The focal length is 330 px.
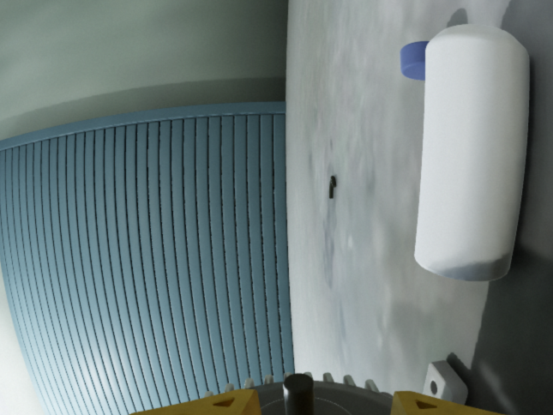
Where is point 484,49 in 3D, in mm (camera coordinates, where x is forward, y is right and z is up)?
(88, 67, 57)

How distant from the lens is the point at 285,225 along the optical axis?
6.665 feet

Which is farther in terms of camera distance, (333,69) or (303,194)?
(303,194)

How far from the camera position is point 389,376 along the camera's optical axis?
0.268m

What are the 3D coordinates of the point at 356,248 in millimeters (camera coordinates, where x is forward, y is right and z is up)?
(392, 97, -49)

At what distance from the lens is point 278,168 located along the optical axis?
2.013 meters

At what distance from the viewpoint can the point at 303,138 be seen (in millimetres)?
971

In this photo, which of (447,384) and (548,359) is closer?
(548,359)

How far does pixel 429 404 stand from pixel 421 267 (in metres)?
0.162

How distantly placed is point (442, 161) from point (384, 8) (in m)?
0.239

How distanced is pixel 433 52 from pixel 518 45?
33mm

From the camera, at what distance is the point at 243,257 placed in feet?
6.671

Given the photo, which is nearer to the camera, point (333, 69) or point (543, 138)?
point (543, 138)

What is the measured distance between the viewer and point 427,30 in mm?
187

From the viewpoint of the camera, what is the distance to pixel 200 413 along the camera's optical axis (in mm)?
63

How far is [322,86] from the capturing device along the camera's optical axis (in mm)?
619

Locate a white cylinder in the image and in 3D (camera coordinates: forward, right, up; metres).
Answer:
(477, 94), at (0.093, 0.065, 0.041)

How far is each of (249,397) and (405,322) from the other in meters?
0.202
